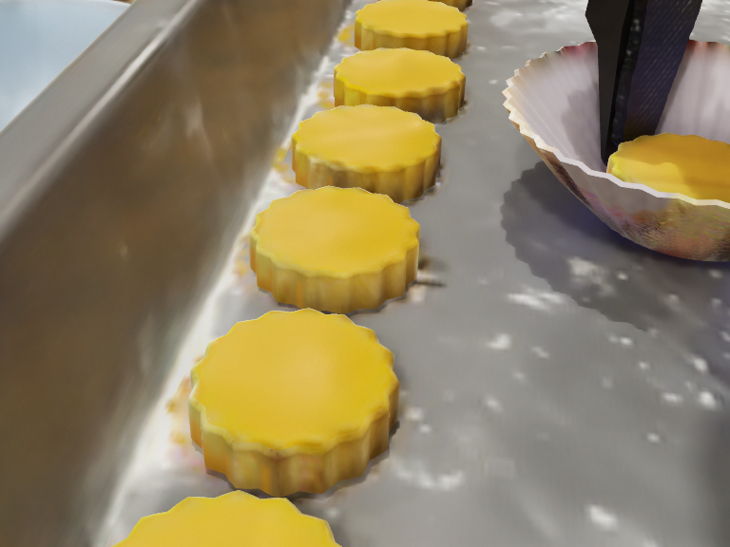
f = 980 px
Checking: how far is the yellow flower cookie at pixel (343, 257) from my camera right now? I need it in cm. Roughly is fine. Around 19 centimeters.
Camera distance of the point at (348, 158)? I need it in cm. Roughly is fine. Around 23 centimeters.
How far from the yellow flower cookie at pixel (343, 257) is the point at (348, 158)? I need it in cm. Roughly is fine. Around 4 centimeters.
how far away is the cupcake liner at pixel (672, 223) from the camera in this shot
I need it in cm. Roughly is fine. Around 19 centimeters.
